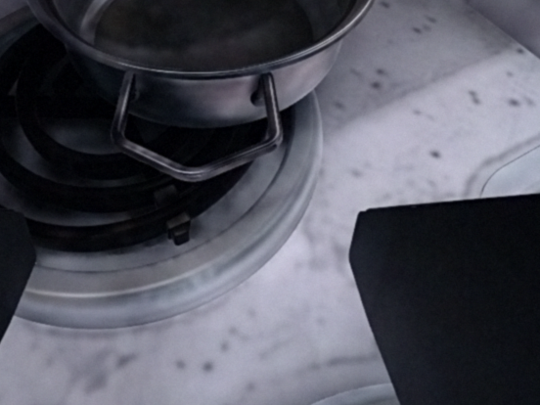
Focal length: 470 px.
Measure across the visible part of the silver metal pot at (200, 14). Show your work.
True span ≈ 7.0 cm
Opposite edges: (52, 34), (347, 34)
Span in the image = 347 - 52 = 295 px
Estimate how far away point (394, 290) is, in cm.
6.6
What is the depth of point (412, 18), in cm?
19.2
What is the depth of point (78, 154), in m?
0.13
